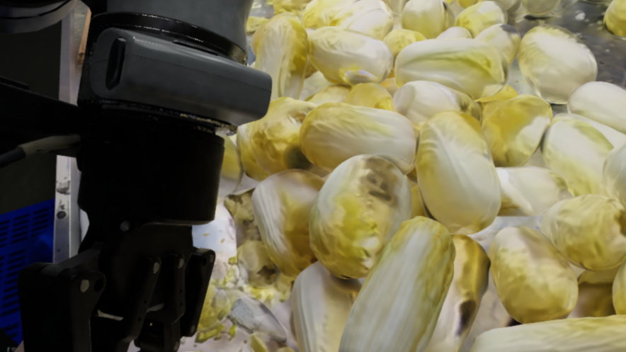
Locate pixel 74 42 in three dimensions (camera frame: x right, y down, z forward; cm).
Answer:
(-51.9, -29.1, 98.8)

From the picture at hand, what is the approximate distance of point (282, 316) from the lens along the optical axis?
17.52 inches

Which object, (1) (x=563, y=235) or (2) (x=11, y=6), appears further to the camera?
(1) (x=563, y=235)

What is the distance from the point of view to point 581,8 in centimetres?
91.6

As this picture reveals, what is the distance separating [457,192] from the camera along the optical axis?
16.35 inches

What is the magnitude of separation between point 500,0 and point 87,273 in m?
0.86

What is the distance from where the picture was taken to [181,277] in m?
0.27

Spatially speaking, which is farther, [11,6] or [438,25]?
[438,25]

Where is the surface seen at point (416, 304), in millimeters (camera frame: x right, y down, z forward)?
(73, 90, 316)

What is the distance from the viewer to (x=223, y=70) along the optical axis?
19.2 cm

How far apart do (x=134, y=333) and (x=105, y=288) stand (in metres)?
0.03

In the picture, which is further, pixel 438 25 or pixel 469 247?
pixel 438 25

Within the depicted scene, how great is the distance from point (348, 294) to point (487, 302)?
0.15 metres

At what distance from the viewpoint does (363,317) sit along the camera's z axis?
31.4 centimetres

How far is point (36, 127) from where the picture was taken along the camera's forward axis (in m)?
0.25

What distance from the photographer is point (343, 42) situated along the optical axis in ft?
2.10

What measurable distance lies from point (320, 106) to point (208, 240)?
0.20 meters
